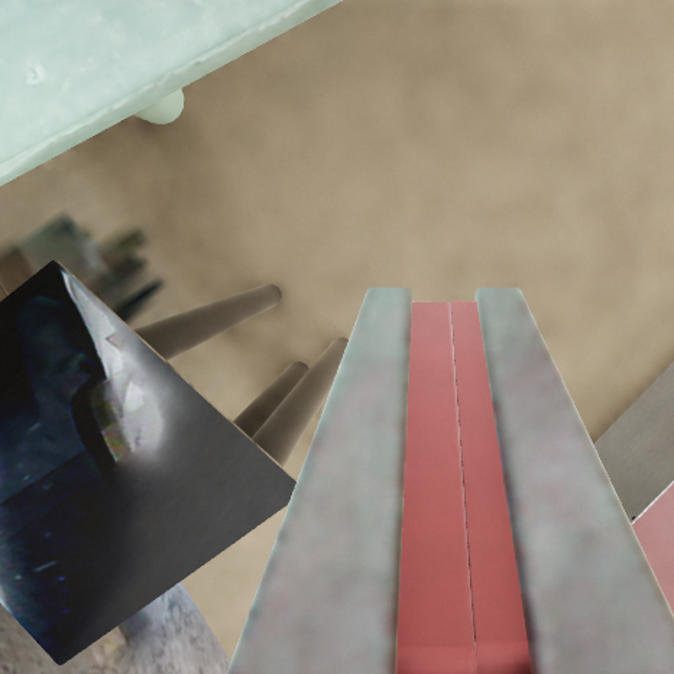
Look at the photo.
| left or right from the jaws to the black stool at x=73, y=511 | left |
| the surface at x=44, y=423 fingertip range | 0.39 m |
| the black stool range from camera | 0.41 m |
| the surface at x=52, y=87 distance from fingertips | 0.29 m |
